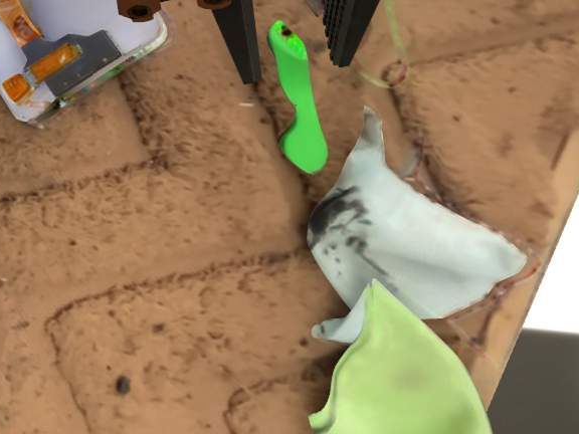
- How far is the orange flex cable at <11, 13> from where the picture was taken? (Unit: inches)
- 8.6 inches
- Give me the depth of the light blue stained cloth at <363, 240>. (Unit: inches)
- 7.5 inches
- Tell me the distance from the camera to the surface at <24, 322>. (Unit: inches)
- 8.2 inches
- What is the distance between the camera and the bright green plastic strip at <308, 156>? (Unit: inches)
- 8.4 inches
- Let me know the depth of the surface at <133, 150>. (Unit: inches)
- 8.6 inches
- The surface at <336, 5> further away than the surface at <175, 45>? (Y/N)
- N
